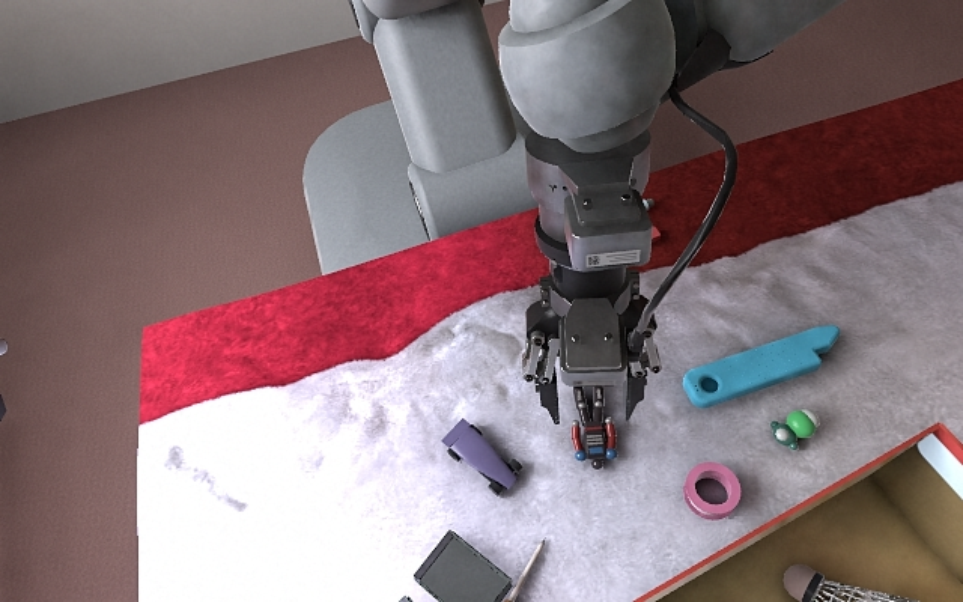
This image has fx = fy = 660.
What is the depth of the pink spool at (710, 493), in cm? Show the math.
Physical size ≈ 4.4 cm
Edge pixels: (699, 516), (724, 466)
Size in the image = √((724 - 699)² + (516 - 466)²) = 56 px
Depth = focal length × physical size / size in the image = 660 × 4.4 / 56 = 51.9 cm
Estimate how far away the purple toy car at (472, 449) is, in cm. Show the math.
Physical size ≈ 7.2 cm
Edge pixels: (450, 430), (514, 484)
Size in the image = √((514 - 450)² + (484 - 430)²) = 84 px
Depth = focal length × physical size / size in the image = 660 × 7.2 / 84 = 56.6 cm
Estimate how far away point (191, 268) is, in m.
1.473
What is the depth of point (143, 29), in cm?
176.1
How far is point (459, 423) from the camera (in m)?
0.590
